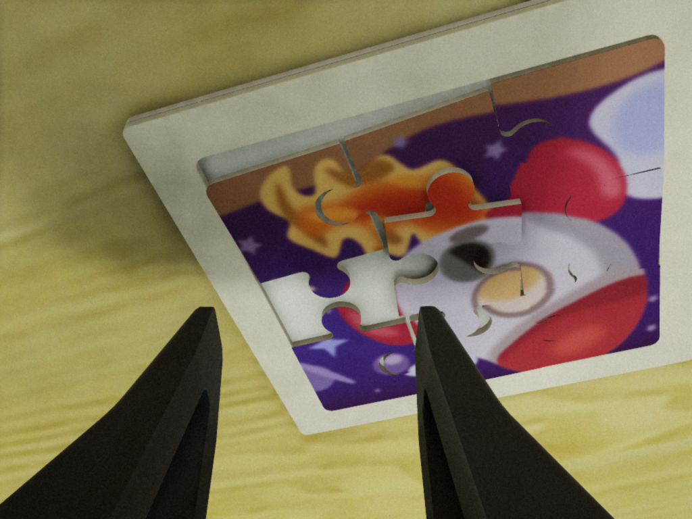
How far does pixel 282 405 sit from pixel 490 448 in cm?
12.1

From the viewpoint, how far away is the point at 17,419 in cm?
20.3

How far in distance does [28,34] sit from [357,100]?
0.198ft

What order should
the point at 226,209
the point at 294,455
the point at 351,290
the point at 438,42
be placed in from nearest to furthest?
the point at 438,42 → the point at 226,209 → the point at 351,290 → the point at 294,455

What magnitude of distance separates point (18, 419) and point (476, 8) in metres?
0.170

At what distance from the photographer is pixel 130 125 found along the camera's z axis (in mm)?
133

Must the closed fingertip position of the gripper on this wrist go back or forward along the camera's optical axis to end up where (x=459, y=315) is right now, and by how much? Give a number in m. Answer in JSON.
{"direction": "forward", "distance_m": 0.036}

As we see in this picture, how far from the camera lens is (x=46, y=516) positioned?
0.076 meters

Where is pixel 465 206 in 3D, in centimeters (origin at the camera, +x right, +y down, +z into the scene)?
(2.5, -1.1, 14.6)

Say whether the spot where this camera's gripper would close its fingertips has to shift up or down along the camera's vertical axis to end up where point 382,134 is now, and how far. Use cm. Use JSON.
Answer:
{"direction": "up", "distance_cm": 3.7}

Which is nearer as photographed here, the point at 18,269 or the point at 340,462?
the point at 18,269

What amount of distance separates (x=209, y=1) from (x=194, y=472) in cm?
8.1

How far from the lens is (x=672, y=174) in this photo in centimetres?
14.4

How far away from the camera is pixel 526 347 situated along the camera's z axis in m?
0.180

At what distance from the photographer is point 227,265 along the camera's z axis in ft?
0.519

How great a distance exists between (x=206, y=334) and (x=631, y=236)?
0.317ft

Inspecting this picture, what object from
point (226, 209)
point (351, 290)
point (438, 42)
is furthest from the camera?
point (351, 290)

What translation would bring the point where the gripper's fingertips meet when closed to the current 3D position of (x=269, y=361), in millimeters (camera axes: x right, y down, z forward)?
(-15, 14, 49)

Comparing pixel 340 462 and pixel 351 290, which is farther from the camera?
pixel 340 462

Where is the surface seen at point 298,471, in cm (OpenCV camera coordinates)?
(-1.5, 6.9, 22.6)

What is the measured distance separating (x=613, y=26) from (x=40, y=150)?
113 mm

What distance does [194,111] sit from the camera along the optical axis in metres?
0.131

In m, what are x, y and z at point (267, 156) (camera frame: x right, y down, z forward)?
(-0.016, -0.021, 0.141)

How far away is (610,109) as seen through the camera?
0.133m

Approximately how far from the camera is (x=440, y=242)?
0.500ft

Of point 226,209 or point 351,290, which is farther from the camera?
point 351,290

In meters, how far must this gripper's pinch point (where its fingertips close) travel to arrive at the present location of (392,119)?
0.043
